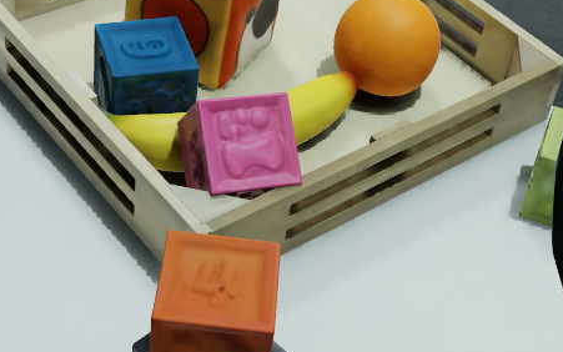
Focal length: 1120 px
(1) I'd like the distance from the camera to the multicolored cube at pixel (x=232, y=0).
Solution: 70.1 cm
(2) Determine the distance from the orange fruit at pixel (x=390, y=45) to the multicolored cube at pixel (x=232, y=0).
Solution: 10.6 cm
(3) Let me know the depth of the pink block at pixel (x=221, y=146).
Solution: 61.6 cm
